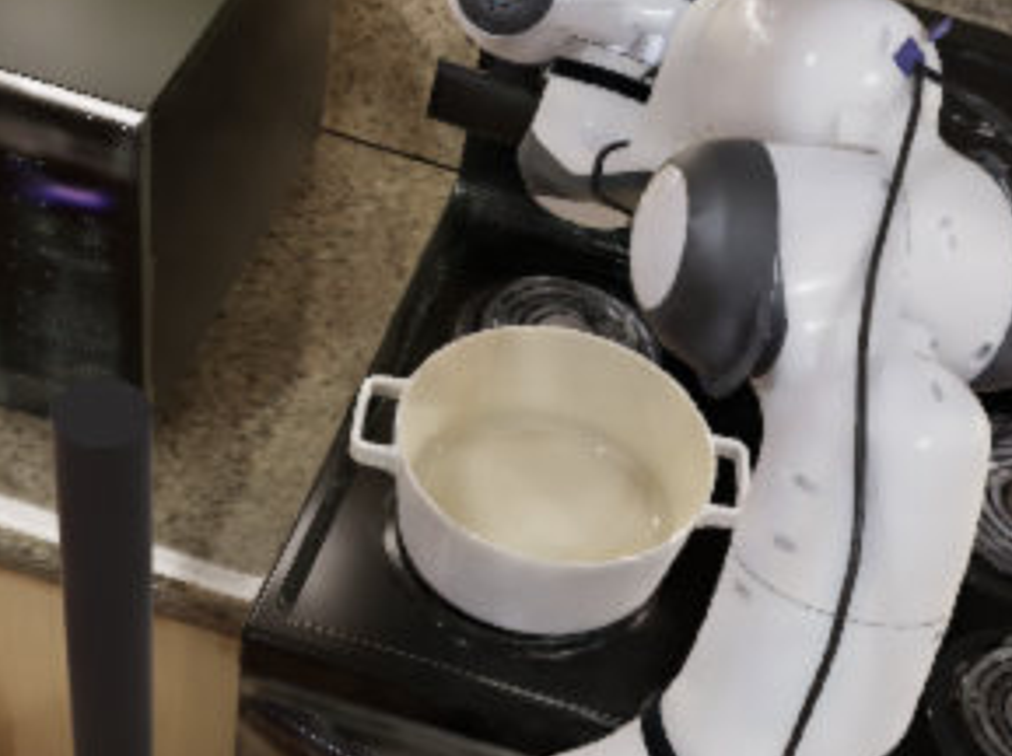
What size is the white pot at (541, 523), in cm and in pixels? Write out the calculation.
Real span ≈ 25.3 cm
Opposite edges: (447, 346), (650, 592)
Span in pixels = √((650 − 447)² + (592 − 346)²) = 319 px
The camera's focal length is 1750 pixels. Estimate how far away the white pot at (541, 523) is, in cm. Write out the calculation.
Depth = focal length × real span / span in pixels = 1750 × 25.3 / 319 = 138.8 cm
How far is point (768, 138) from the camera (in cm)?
86.9
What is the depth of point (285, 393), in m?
1.528
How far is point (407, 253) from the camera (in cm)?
167.7
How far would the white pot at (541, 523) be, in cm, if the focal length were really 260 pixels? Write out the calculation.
Depth = focal length × real span / span in pixels = 260 × 25.3 / 319 = 20.6 cm
